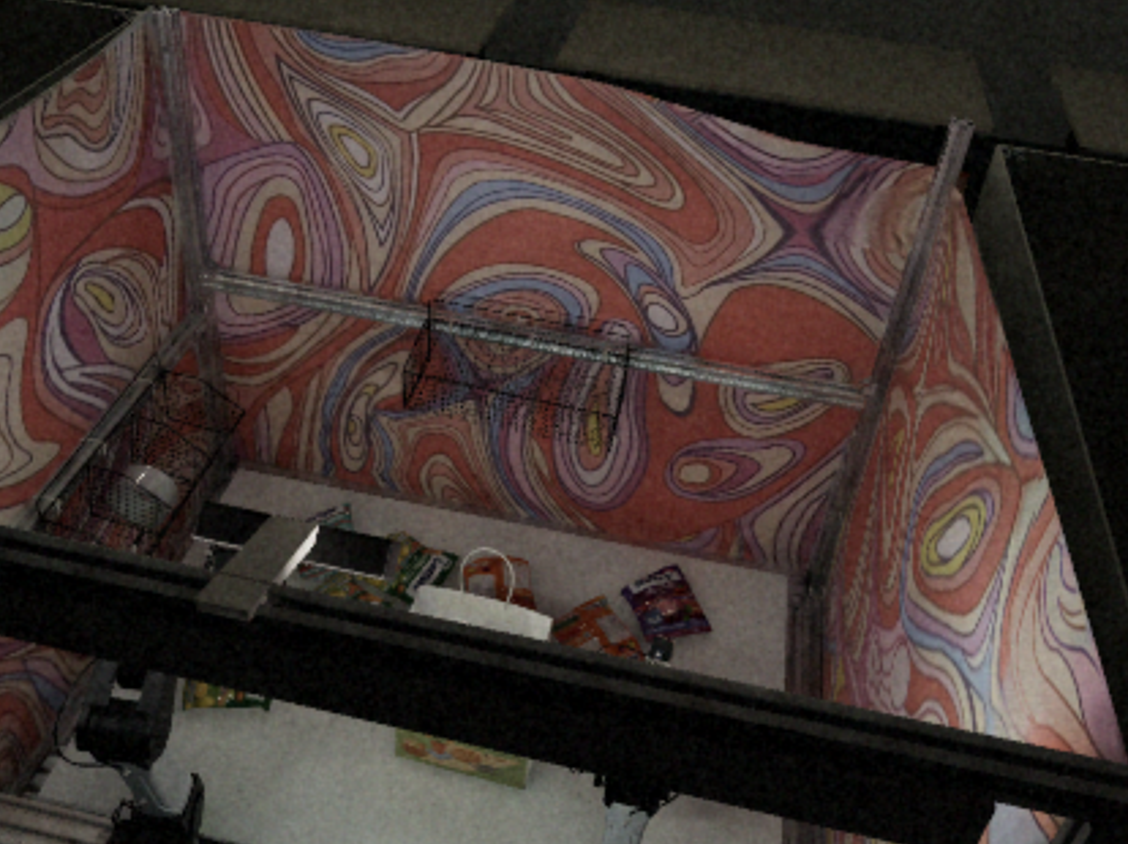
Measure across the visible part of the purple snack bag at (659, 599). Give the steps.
Actual size ≈ 12.5 cm
Edge pixels: (648, 577), (679, 636)
Size in the image = √((679 - 648)² + (636 - 577)²) = 67 px
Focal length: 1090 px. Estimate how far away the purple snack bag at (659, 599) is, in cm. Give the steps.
Depth = focal length × actual size / size in the image = 1090 × 12.5 / 67 = 203.4 cm
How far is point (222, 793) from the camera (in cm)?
163.5
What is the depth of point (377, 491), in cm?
218.4
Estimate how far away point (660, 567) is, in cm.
206.0
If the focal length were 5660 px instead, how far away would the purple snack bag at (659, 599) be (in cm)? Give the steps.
Depth = focal length × actual size / size in the image = 5660 × 12.5 / 67 = 1056.0 cm
